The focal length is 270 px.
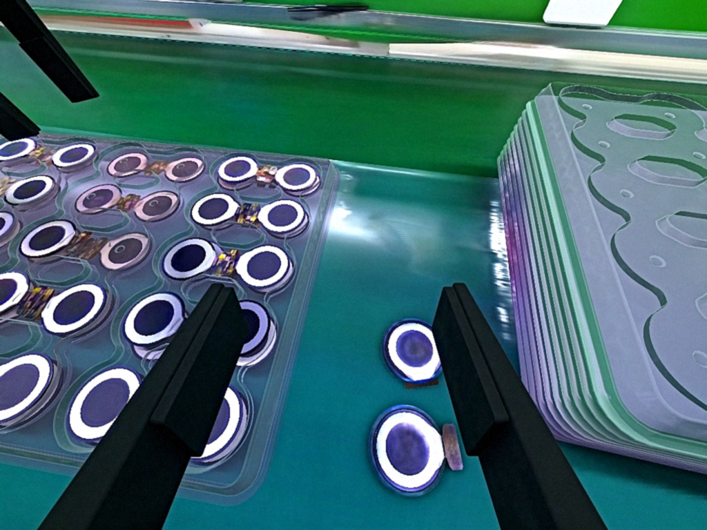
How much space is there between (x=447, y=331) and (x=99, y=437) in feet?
0.707

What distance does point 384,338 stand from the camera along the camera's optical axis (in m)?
0.210

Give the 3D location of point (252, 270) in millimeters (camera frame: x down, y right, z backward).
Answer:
(5, -84, -222)

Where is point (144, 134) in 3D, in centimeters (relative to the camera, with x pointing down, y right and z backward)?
(-18.6, -29.8, -38.1)

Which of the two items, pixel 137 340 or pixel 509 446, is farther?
pixel 137 340

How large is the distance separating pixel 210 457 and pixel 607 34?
0.754m

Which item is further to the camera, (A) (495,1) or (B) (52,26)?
(B) (52,26)

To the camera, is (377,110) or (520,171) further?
(377,110)

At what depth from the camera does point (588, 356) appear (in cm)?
14.3

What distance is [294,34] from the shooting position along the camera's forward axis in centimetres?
51.1

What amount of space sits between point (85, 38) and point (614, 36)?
99.6 cm

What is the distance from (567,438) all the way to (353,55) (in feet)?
2.079

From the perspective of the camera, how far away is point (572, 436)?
0.540 feet

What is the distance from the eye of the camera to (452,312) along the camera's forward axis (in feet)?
0.257

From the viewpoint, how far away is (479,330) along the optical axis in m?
0.072

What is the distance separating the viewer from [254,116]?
15.97 inches

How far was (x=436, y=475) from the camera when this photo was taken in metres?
0.165
